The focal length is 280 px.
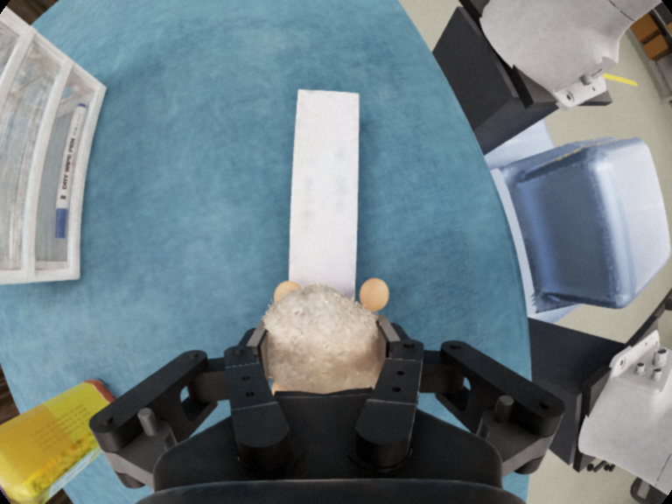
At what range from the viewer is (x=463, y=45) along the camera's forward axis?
0.26 m

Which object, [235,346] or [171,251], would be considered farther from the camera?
[171,251]

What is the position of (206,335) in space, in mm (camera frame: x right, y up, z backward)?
(-106, -69, -210)

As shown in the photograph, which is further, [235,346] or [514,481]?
[514,481]

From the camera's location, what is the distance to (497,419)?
0.06 meters

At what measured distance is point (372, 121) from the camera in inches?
8.64

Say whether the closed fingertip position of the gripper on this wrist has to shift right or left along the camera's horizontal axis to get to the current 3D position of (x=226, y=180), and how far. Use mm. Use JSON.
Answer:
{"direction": "left", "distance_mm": 82}

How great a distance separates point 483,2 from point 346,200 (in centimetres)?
32.4

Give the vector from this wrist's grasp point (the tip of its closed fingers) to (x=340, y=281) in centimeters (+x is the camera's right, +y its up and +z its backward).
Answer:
(0.9, 2.8, -2.6)

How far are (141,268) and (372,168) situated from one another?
0.21 meters

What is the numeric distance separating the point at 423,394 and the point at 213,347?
0.18 m

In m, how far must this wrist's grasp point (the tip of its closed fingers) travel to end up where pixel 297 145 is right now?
0.12

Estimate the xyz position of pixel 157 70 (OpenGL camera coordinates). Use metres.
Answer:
(-0.185, 0.189, -0.211)

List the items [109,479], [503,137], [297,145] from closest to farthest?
[297,145]
[109,479]
[503,137]

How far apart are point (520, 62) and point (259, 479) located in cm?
36.3

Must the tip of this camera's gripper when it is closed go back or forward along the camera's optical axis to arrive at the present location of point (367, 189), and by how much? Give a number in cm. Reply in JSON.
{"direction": "forward", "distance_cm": 7.0}

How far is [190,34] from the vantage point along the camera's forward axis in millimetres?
214

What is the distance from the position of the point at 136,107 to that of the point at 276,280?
229 millimetres

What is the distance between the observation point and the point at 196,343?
0.686 ft

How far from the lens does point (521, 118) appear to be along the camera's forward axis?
1.008ft

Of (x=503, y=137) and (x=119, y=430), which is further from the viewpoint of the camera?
(x=503, y=137)

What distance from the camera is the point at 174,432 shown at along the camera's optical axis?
0.235ft

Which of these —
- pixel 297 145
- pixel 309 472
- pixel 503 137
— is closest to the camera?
pixel 309 472

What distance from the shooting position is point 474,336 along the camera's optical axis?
220 mm

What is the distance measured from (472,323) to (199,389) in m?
0.21

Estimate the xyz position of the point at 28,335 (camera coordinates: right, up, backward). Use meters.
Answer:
(-0.394, -0.107, -0.196)

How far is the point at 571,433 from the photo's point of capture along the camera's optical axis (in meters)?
0.23
